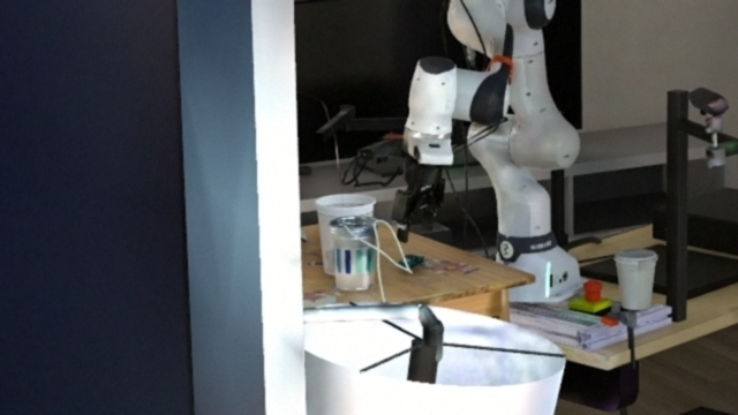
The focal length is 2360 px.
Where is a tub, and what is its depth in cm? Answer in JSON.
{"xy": [633, 295], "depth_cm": 494.6}
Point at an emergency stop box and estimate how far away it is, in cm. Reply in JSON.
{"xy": [590, 306], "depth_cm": 495.7}
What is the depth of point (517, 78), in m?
4.87
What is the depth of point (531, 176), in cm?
501.1
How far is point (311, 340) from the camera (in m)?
3.02
